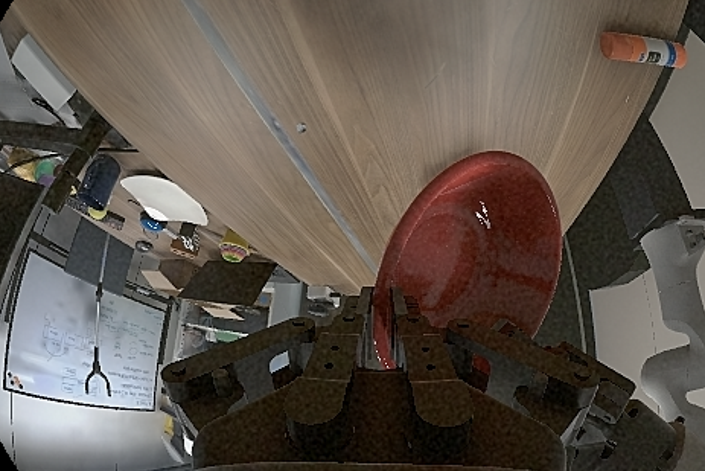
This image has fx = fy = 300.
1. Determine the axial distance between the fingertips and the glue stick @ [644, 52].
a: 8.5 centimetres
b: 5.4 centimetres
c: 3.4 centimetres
b
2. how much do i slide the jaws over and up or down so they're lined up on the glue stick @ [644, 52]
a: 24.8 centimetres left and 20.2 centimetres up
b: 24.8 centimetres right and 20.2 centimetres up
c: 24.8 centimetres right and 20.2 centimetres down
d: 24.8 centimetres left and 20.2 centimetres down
b
